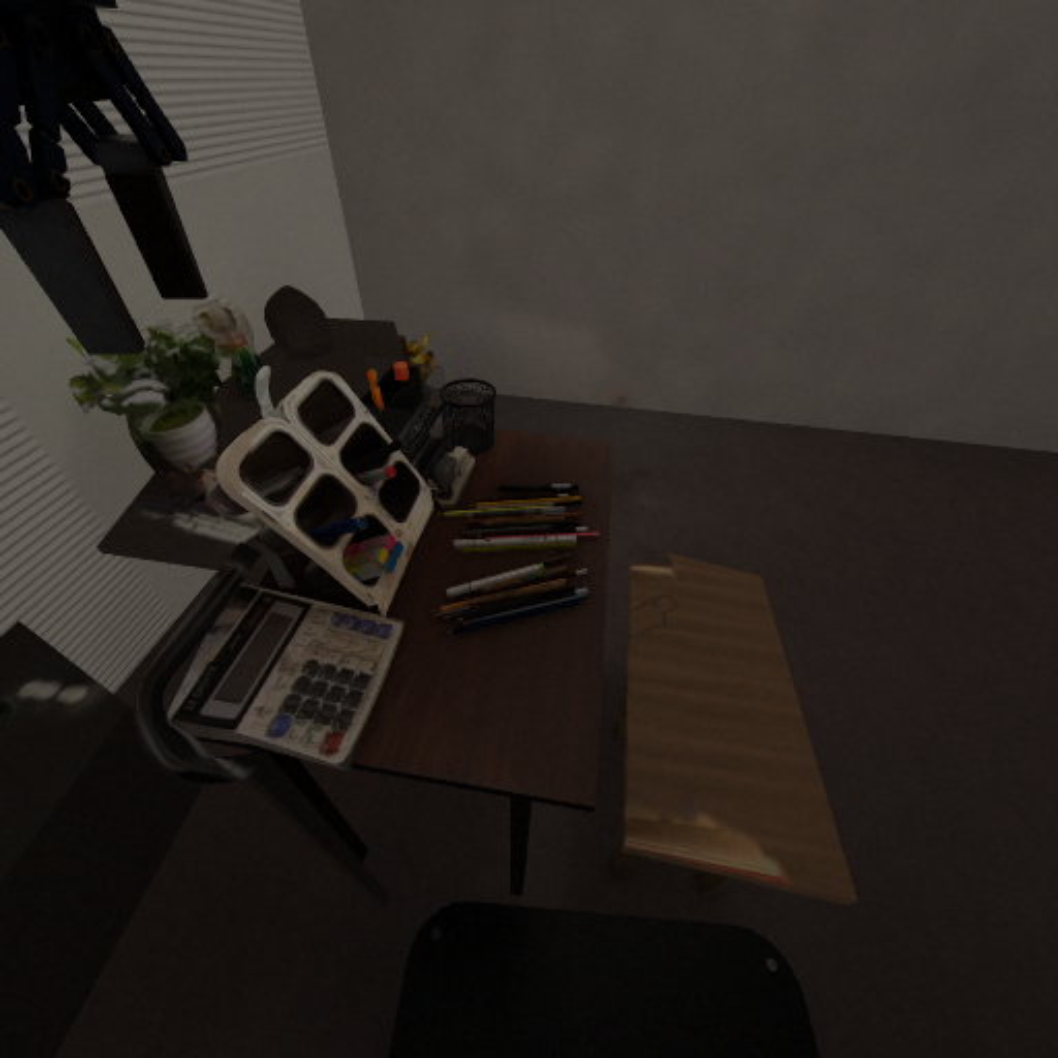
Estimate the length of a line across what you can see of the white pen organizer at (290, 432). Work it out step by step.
True size ≈ 25.0 cm
Opposite edges: (229, 444), (421, 531)
Size in the image = √((421 − 229)² + (531 − 444)²) = 211 px
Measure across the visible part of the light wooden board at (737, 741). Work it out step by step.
True size ≈ 54.1 cm
Opposite edges: (733, 884), (742, 572)
Size in the image = √((742 − 733)² + (884 − 572)²) = 312 px
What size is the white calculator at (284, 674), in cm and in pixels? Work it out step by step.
True size ≈ 18.3 cm
Opposite edges: (196, 654), (377, 696)
Size in the image = √((377 − 196)² + (696 − 654)²) = 186 px
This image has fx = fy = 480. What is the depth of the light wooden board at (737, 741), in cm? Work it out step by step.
Depth = focal length × true size ÷ size in the image = 480 × 54.1 ÷ 312 = 83.2 cm
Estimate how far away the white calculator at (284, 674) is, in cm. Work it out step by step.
Depth = focal length × true size ÷ size in the image = 480 × 18.3 ÷ 186 = 47.2 cm
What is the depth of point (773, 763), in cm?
70.9
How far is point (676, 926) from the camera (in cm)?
62.5
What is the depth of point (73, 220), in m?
0.176
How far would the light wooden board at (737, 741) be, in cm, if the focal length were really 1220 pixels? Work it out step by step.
Depth = focal length × true size ÷ size in the image = 1220 × 54.1 ÷ 312 = 211.5 cm
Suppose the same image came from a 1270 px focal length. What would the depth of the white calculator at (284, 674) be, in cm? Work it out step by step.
Depth = focal length × true size ÷ size in the image = 1270 × 18.3 ÷ 186 = 125.0 cm
